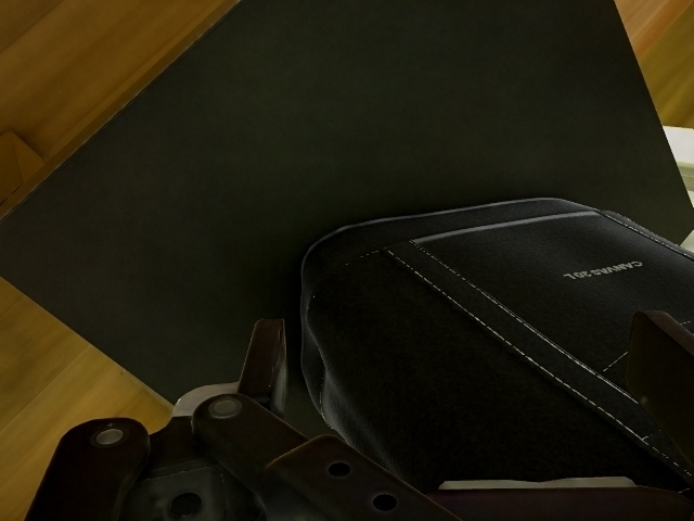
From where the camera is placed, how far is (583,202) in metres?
0.67

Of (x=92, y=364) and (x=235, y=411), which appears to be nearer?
(x=235, y=411)

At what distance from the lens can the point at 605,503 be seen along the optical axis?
0.297ft

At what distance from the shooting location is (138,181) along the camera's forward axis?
1.451 ft

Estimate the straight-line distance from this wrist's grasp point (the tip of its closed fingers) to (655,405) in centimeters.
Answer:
5.2

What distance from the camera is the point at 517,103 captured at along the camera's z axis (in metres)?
0.59

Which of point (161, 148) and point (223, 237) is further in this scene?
point (223, 237)

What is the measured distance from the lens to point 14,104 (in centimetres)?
77.7

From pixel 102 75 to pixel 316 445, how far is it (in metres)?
0.83

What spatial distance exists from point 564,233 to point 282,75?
26.8 cm

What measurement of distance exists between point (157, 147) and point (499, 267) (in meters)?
0.26

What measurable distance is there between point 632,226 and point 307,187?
307mm

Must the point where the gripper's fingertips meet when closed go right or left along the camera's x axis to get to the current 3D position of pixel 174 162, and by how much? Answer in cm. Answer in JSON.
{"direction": "left", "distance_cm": 15.1}

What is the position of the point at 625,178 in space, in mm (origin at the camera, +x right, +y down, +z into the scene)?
(306, -90, 693)

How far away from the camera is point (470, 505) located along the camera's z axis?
0.296 ft

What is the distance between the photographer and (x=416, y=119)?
1.773 feet

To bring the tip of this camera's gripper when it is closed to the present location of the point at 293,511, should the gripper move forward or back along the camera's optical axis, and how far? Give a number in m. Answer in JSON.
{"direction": "back", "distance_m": 0.082}

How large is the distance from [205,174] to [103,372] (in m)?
0.57

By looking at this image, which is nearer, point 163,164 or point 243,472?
point 243,472

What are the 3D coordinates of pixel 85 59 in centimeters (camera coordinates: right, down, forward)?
(-33.3, -25.6, 80.1)

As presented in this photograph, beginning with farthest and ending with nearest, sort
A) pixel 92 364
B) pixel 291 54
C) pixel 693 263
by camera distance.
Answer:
pixel 92 364
pixel 693 263
pixel 291 54

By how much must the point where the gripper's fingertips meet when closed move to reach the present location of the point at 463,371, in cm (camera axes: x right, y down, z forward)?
(3.9, 4.5, 18.9)

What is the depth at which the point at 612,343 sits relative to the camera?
392mm

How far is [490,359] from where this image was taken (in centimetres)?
37.0

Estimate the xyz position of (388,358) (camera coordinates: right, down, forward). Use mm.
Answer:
(25, 60, 383)

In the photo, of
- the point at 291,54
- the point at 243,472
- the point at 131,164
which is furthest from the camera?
the point at 291,54

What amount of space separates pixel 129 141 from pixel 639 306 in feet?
1.22
